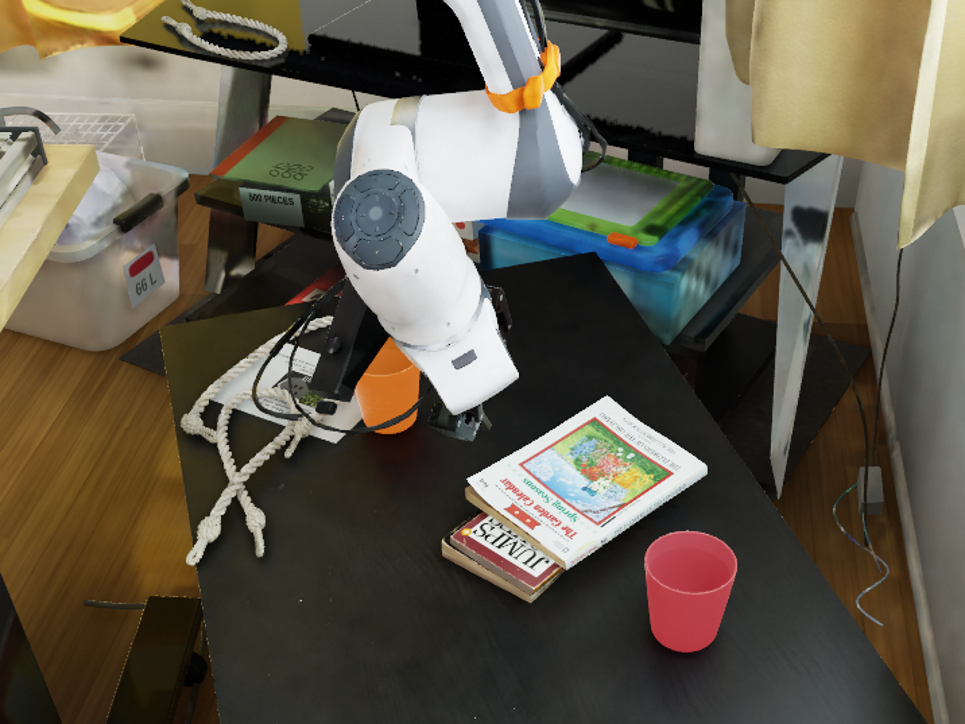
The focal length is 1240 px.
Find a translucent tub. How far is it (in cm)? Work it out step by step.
Position in the image: (126, 258)
Endpoints: (72, 346), (167, 165)
Size in the image = √((167 − 72)² + (346 − 165)²) = 204 px
True size ≈ 37.7 cm
Depth = focal length × true size ÷ size in the image = 1240 × 37.7 ÷ 204 = 229.2 cm
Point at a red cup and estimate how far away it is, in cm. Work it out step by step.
Position in the image: (673, 565)
Endpoints: (690, 531), (690, 652)
Size in the image = 652 − 531 = 121 px
True size ≈ 10.3 cm
Depth = focal length × true size ÷ size in the image = 1240 × 10.3 ÷ 121 = 105.6 cm
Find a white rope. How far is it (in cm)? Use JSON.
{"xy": [254, 518], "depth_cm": 118.2}
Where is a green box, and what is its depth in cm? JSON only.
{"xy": [305, 163], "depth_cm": 200.9}
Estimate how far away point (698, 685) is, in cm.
103.7
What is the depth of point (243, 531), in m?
1.199
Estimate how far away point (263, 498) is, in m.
1.236
